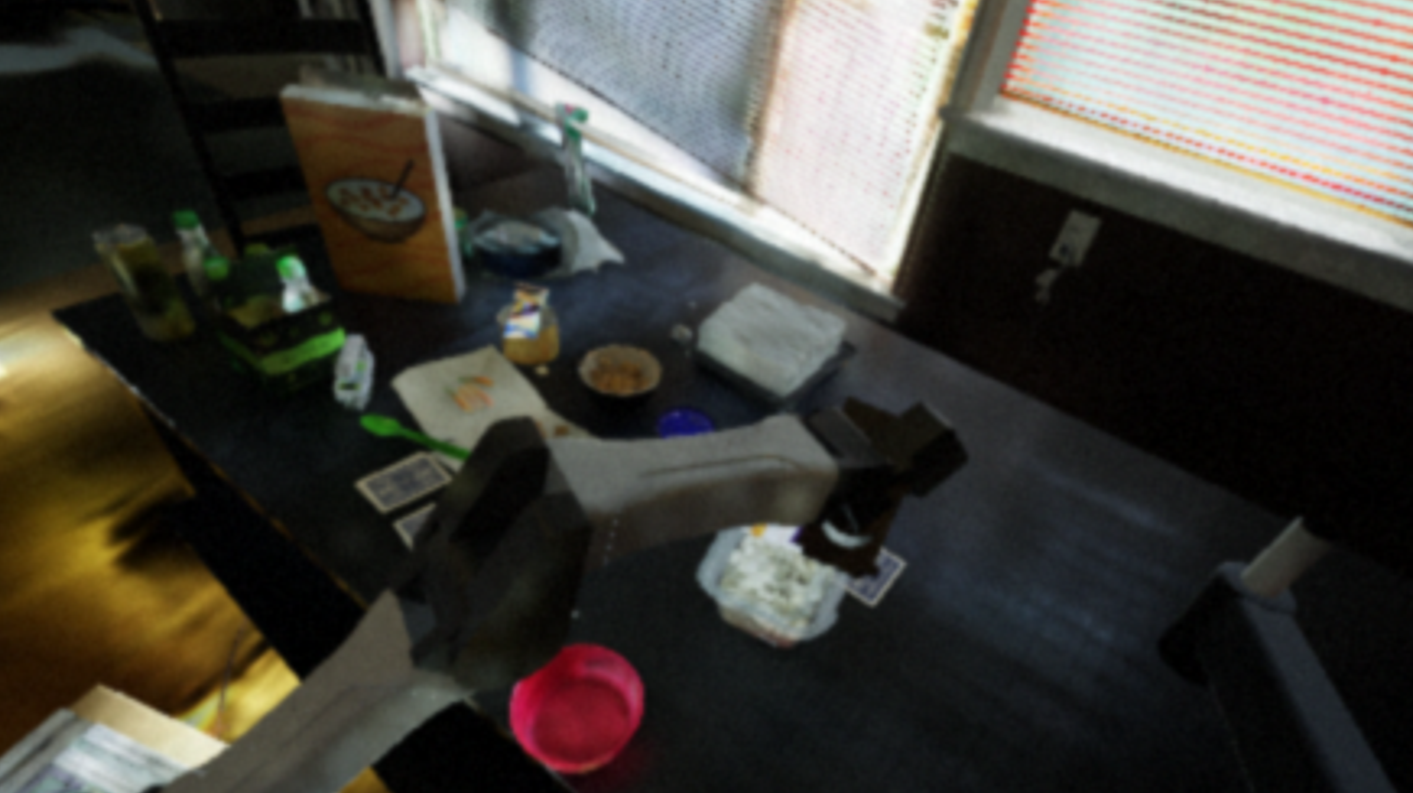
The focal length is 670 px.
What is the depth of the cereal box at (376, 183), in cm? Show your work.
Physical size ≈ 20.5 cm
Edge pixels: (312, 195), (444, 172)
Size in pixels = √((444 - 312)² + (195 - 172)²) = 134 px
Distance from the camera = focal length × physical size / size in pixels = 670 × 20.5 / 134 = 102.5 cm
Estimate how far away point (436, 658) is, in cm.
35.3
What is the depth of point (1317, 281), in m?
1.281
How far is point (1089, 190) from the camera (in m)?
1.398
